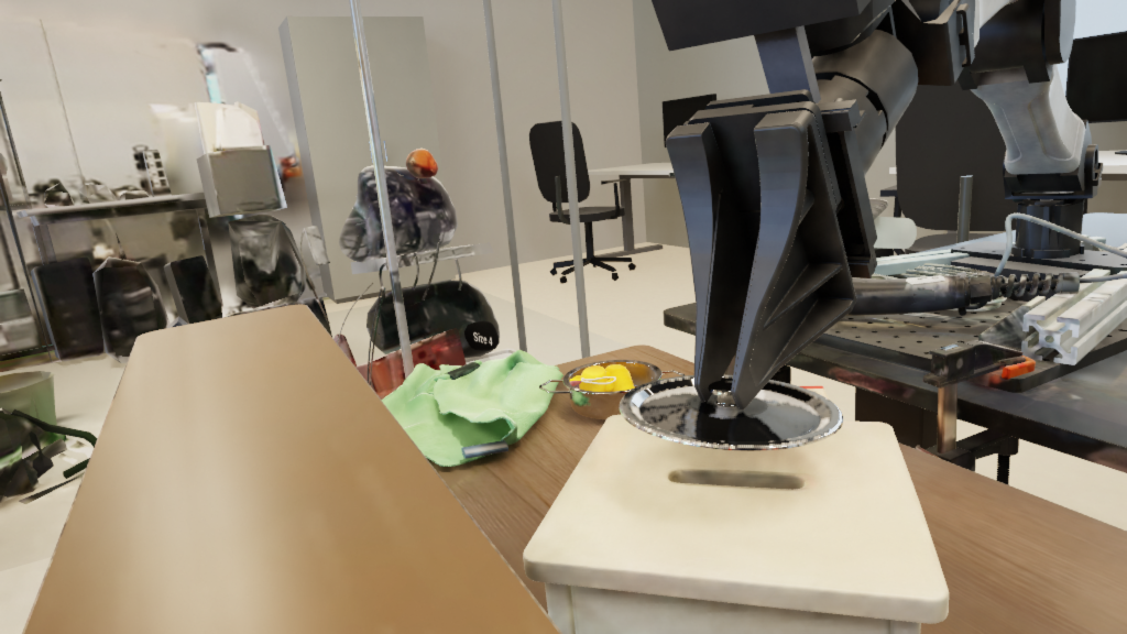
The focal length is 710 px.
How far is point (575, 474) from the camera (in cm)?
33.6
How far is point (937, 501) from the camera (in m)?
0.490
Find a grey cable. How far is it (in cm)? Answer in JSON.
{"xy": [1112, 250], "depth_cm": 62.4}
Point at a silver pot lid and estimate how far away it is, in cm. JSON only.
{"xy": [780, 413], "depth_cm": 31.3}
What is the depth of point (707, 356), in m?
0.321
